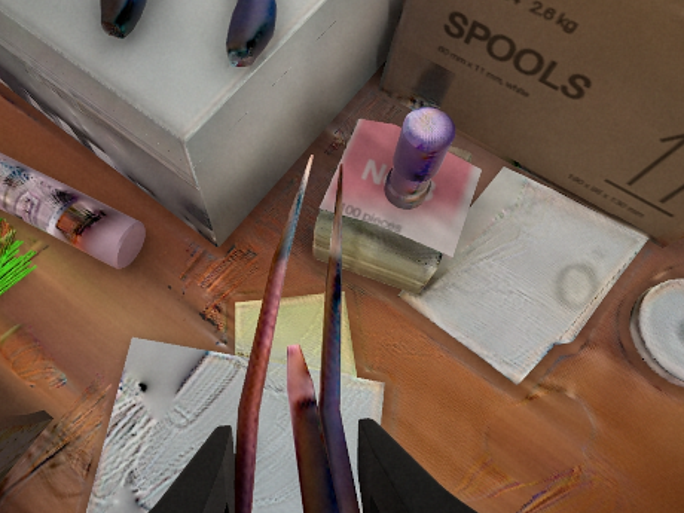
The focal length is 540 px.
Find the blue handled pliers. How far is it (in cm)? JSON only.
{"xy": [256, 12], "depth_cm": 20.7}
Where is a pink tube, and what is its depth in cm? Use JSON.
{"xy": [3, 185], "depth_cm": 28.8}
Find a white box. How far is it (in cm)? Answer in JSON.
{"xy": [284, 128], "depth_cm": 27.5}
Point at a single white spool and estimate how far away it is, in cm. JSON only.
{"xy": [669, 338], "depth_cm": 27.6}
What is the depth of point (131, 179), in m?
0.31
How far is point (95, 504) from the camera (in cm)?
25.5
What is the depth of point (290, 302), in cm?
29.2
